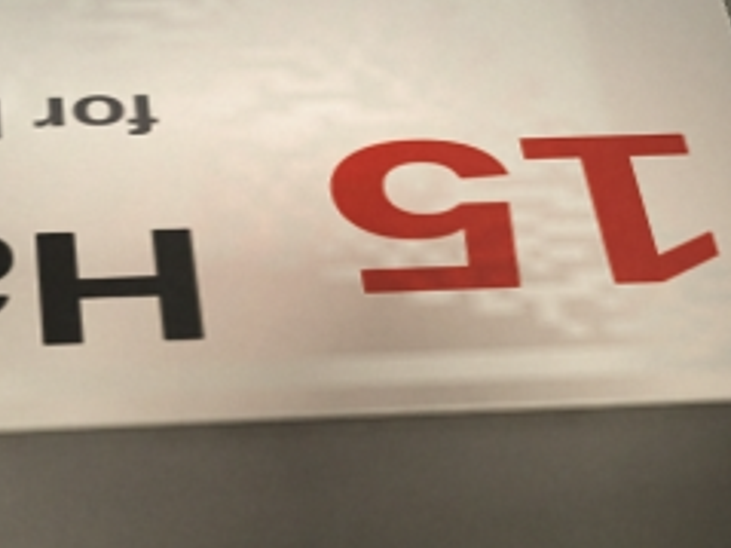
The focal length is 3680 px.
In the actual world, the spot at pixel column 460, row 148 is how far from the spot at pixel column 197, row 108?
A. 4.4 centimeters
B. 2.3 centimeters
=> B.
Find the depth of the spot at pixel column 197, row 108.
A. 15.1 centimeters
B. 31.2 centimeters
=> B.
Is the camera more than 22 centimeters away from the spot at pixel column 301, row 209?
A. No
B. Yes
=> B.
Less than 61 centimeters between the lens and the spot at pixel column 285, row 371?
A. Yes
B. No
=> A.
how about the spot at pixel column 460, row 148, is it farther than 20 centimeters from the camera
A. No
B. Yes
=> B.
